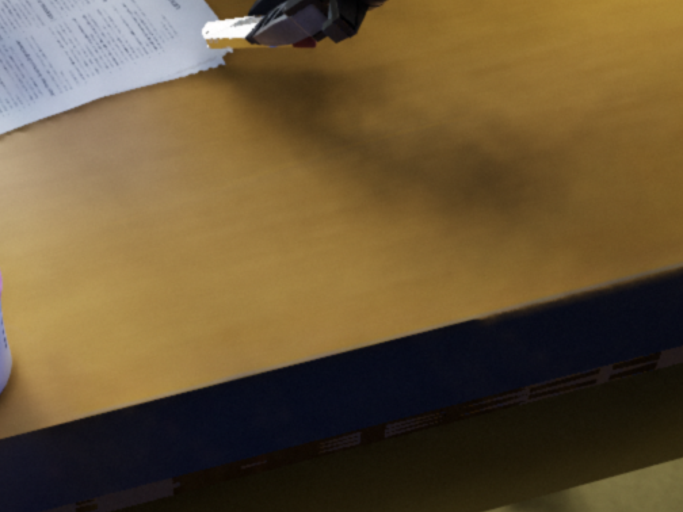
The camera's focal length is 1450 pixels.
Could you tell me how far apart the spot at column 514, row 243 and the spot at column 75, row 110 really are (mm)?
Estimated: 356 millimetres.
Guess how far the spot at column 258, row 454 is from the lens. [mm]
956 millimetres from the camera.
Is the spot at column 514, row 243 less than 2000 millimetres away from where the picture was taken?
Yes.
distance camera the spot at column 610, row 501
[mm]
Close to 1855 millimetres.
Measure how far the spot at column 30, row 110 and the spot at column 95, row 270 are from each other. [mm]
approx 168 millimetres
